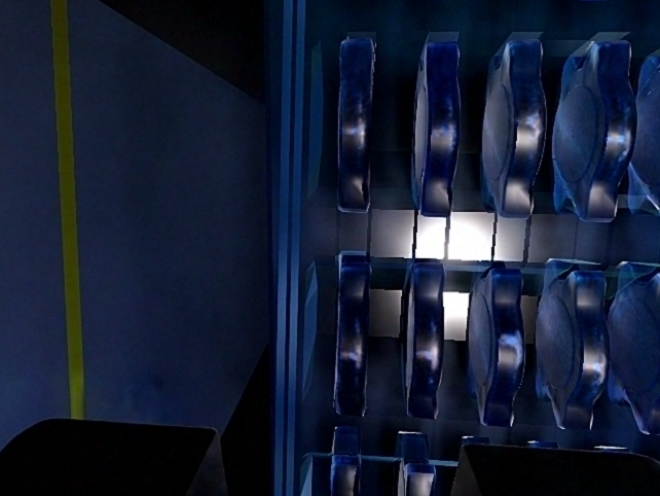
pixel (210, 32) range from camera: 444 mm.
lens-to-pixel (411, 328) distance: 129 mm.
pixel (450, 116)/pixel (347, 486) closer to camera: Pixel (450, 116).
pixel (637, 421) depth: 134 mm.
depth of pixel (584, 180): 123 mm.
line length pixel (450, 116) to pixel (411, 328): 56 mm.
